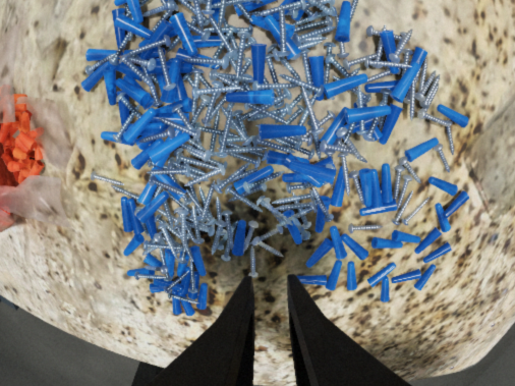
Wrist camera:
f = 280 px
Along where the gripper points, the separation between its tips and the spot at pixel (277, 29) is 79 millimeters.
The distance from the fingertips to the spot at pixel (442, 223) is 169 millimeters.
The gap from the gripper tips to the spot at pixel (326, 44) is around 136 millimeters.
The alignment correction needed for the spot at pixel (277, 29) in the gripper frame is 6 millimeters right and 102 millimeters up.
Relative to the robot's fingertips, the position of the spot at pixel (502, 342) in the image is lower.
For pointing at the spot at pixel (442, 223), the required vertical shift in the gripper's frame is down.
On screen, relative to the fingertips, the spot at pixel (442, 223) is higher.
